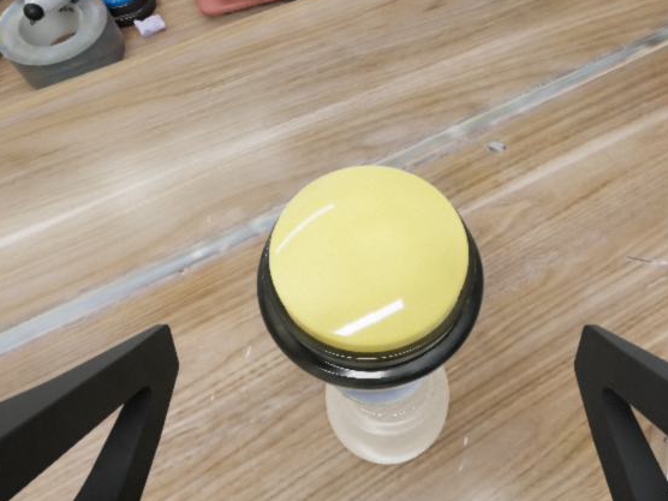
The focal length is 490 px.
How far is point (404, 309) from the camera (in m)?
0.159
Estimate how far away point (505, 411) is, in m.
0.374
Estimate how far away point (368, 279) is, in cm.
16.1
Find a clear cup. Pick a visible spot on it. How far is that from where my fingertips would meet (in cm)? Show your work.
Where the fingertips would meet: at (376, 344), depth ≈ 12.1 cm
Clear cup: at (369, 428), depth ≈ 29.5 cm
Ahead = object depth − fingertip depth = 29.5 − 12.1 = 17.4 cm
Right of the fingertips ≈ -0.4 cm
Down from the fingertips ≈ 8.8 cm
Distance = √(ahead² + right² + down²) = √(17.4² + (-0.4)² + 8.8²) = 19.5 cm
